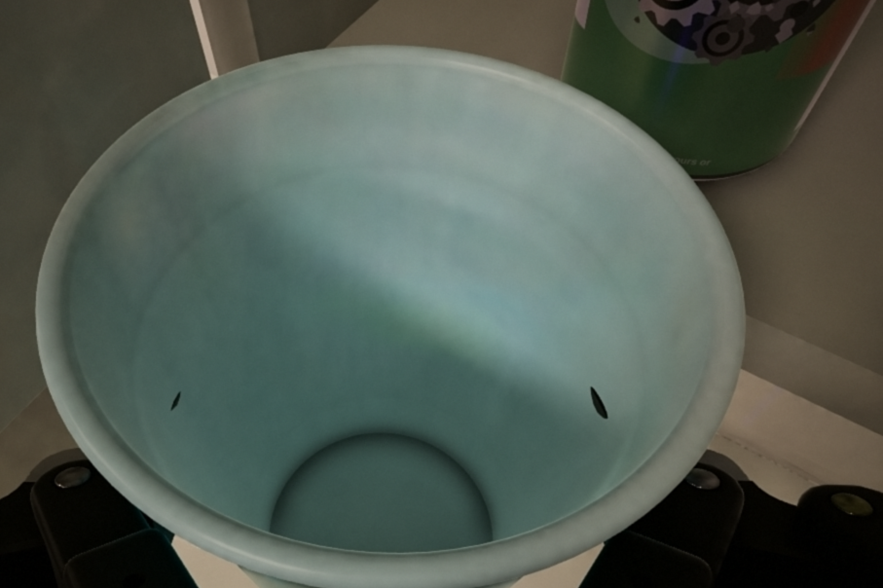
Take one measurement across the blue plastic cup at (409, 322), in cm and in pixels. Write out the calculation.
Physical span ≈ 9.0 cm
Edges: (37, 339), (744, 307)
Span in pixels = √((744 - 37)² + (339 - 307)²) = 708 px
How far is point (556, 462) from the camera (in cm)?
14.8
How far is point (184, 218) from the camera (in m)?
0.125
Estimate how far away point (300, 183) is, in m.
0.139
